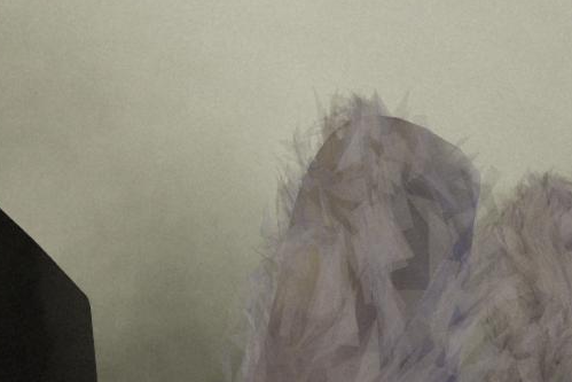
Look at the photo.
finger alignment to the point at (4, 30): Left by 12.5 cm, up by 0.7 cm
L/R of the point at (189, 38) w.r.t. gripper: Left
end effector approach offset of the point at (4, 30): 22.2 cm
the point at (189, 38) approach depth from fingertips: 22.7 cm
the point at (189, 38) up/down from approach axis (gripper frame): Up by 0.3 cm
